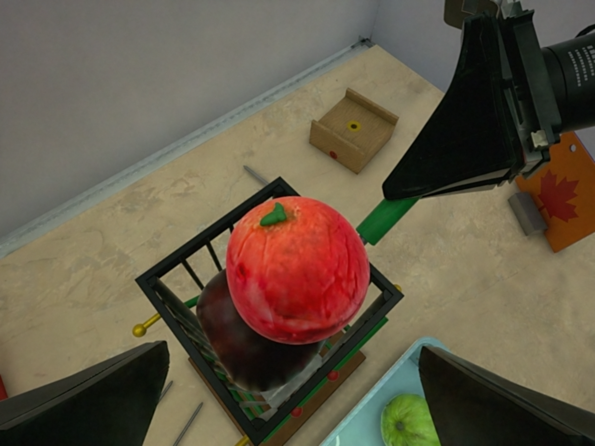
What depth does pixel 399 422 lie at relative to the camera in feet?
1.265

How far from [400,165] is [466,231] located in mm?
384

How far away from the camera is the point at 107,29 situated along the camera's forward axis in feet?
1.422

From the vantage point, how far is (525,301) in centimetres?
51.3

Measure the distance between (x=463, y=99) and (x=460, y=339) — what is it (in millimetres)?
369

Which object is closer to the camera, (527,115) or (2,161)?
(527,115)

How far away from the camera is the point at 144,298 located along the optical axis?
494mm

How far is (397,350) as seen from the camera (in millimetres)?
475

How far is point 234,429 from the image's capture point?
42.6 cm

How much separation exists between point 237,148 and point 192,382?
0.381 m

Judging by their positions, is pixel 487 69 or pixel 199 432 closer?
pixel 487 69

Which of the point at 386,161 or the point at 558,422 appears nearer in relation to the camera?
the point at 558,422

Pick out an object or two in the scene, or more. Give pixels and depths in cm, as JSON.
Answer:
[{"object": "red fake fruit", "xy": [304, 290], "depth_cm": 13.2}, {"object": "light brown wooden block", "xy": [362, 133], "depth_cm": 59.8}]

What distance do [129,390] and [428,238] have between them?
525 mm

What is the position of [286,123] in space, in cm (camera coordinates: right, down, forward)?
(-2.0, -18.6, 65.3)

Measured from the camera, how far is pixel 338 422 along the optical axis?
43.3 centimetres

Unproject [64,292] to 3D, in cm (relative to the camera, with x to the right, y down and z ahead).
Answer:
(-33.0, 9.8, 49.4)

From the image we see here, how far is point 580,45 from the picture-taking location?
0.675 feet
